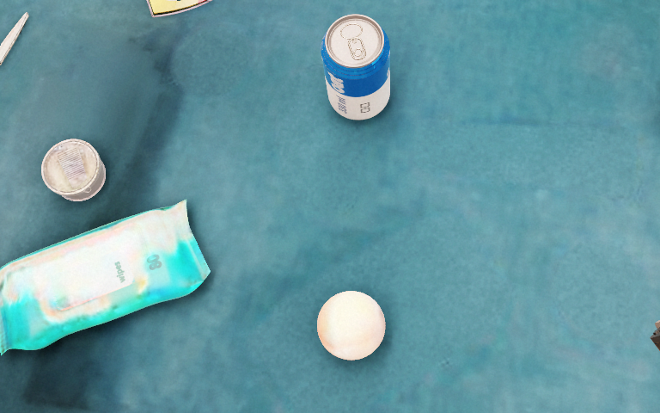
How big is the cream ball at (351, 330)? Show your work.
Actual size ~ 6.2 cm
Endpoints: (351, 290), (351, 359)
Size in the image = 359 - 290 = 69 px
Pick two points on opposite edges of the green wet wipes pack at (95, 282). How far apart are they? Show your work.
Actual size ~ 9.1 cm
Endpoints: (78, 234), (109, 320)
Size in the image = sqrt((109 - 78)**2 + (320 - 234)**2) = 91 px
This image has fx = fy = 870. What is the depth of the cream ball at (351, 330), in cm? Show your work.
Distance from the camera = focal length * actual size / size in the image = 870 * 6.2 / 69 = 78.2 cm
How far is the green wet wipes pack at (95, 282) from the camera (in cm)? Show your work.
Distance from the camera = focal length * actual size / size in the image = 870 * 9.1 / 91 = 87.0 cm
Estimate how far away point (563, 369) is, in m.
0.819
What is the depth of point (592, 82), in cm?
90.7
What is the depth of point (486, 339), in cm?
83.3
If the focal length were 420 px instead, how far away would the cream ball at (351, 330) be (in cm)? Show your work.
Distance from the camera = focal length * actual size / size in the image = 420 * 6.2 / 69 = 37.7 cm
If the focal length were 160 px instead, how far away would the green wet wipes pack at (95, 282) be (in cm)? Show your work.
Distance from the camera = focal length * actual size / size in the image = 160 * 9.1 / 91 = 16.0 cm
